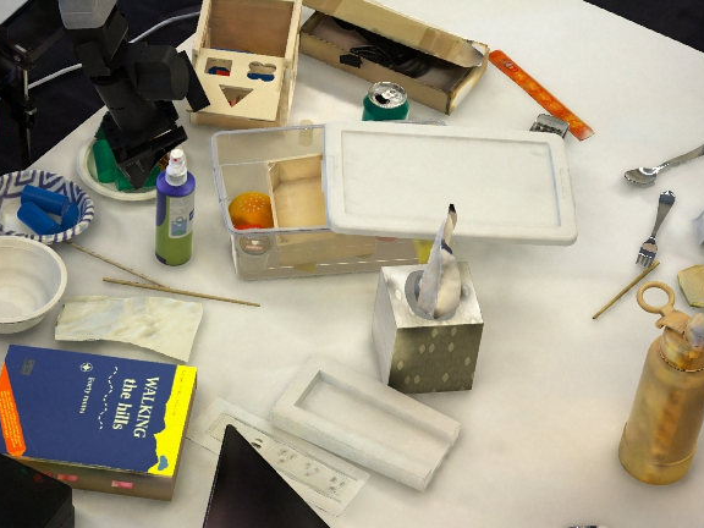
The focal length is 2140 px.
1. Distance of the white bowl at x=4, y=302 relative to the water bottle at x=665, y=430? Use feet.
They're about 2.9 feet apart.
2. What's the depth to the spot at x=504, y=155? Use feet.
The camera is 9.5 feet from the spot at x=504, y=155.
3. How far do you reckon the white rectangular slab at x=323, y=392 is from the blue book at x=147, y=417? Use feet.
It comes to 0.8 feet.
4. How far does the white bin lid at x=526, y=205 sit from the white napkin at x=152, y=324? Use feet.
Looks like 1.7 feet.
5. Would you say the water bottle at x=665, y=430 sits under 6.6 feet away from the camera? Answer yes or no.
No.
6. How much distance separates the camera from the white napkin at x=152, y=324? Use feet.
9.1 feet or so.
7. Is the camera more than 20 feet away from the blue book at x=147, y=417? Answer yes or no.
No.
